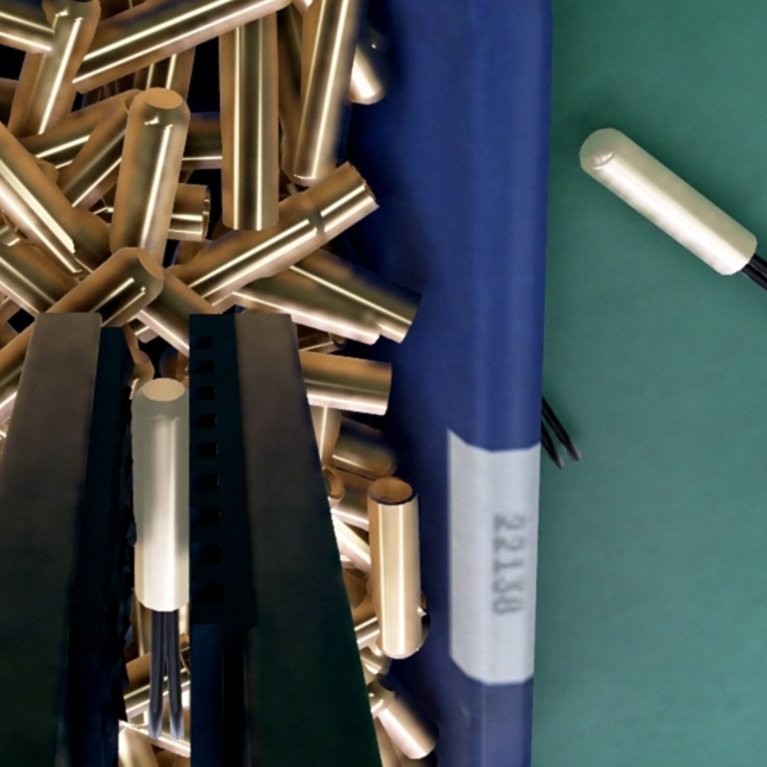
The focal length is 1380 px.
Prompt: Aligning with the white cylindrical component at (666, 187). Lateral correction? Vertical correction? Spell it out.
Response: Right: six centimetres, up: one centimetre.

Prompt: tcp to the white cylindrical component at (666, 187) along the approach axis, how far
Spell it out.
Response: Three centimetres.

